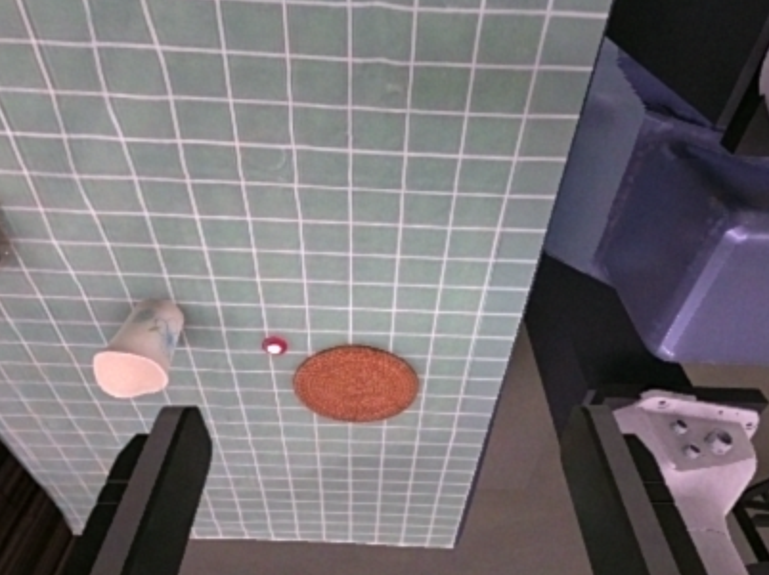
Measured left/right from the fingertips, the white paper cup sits 239 mm to the left.
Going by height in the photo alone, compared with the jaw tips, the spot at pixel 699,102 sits higher.
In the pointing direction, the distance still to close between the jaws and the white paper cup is 248 mm.
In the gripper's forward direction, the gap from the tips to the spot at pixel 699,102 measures 340 mm.
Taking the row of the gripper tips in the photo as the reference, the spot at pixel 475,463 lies below it.
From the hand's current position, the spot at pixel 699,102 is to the right.
